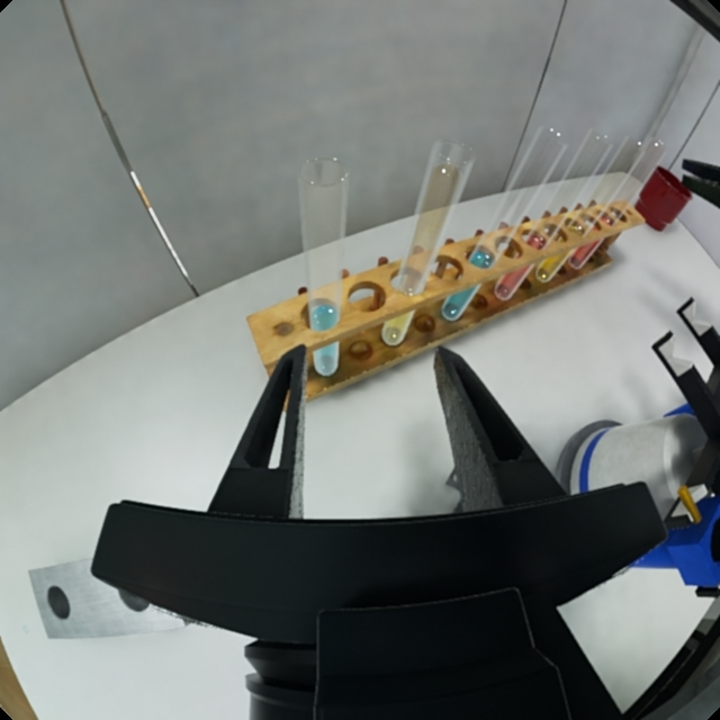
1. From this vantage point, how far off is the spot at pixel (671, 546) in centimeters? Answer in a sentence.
It's 8.7 cm away.
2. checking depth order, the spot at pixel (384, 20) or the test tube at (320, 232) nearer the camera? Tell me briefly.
Closer: the test tube at (320, 232)
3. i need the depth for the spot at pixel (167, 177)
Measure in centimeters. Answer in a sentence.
Its depth is about 19.4 cm.
